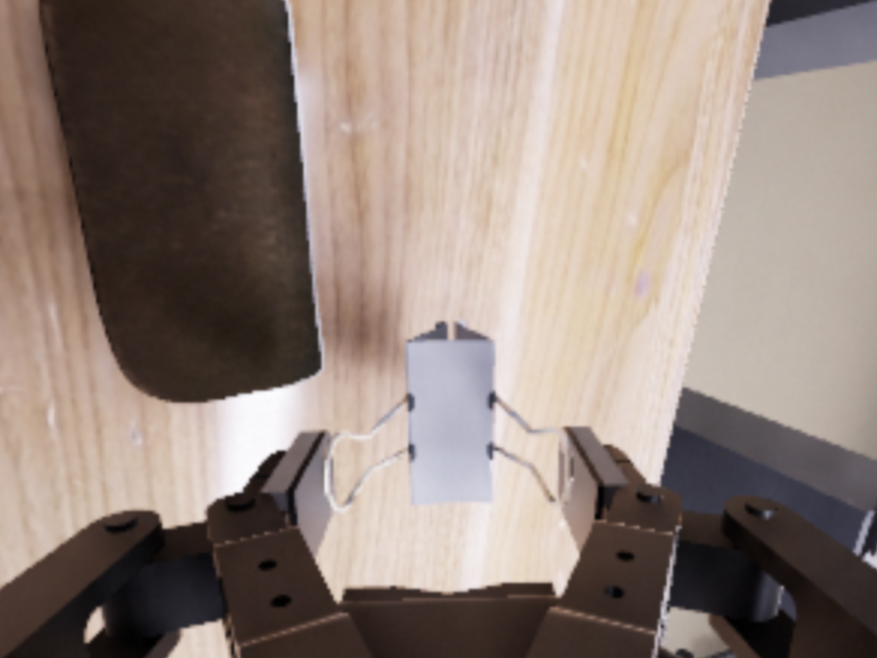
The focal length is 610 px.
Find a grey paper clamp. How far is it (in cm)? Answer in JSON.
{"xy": [436, 386], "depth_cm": 17.3}
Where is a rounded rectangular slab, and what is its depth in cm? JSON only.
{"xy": [193, 43], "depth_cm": 15.5}
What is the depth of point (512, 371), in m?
0.267
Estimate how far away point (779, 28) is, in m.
0.514
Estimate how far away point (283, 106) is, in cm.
16.9
